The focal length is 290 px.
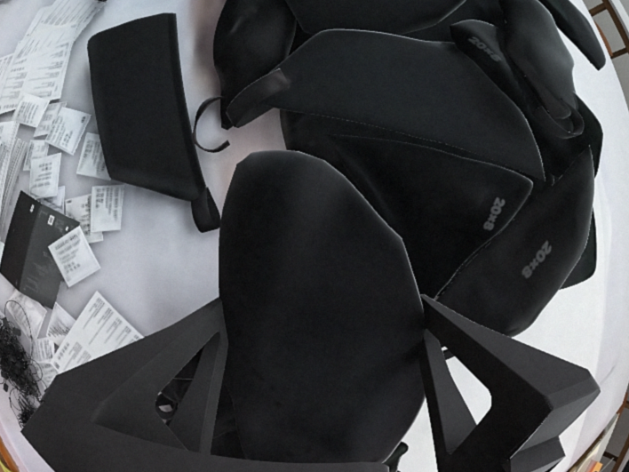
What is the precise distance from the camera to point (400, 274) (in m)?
0.089

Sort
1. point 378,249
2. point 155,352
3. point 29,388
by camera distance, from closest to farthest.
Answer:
point 155,352 → point 378,249 → point 29,388

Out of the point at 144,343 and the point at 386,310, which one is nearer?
the point at 144,343

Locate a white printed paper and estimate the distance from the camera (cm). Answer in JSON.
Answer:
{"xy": [82, 13], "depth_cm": 18.6}

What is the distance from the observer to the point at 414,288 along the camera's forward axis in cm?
9.4

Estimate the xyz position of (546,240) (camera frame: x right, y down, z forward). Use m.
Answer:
(0.186, 0.003, 0.184)

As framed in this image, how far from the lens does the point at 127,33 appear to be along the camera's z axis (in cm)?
17.5

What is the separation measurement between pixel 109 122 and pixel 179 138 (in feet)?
0.199

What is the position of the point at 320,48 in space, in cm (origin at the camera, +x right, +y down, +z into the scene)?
(0.4, -12.3, 16.6)

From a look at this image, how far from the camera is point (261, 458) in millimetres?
111

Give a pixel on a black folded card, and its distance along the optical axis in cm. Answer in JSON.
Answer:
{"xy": [36, 269], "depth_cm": 18.0}

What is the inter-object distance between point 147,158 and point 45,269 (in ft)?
0.483

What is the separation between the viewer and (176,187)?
19.9 cm

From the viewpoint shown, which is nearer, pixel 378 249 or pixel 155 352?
pixel 155 352

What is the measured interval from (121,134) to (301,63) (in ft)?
0.462

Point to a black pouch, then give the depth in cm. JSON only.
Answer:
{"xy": [329, 259], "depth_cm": 8.1}

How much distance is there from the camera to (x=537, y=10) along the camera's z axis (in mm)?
191

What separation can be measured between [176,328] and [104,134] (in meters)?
0.186

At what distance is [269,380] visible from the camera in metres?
0.110

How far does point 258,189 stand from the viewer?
83 millimetres
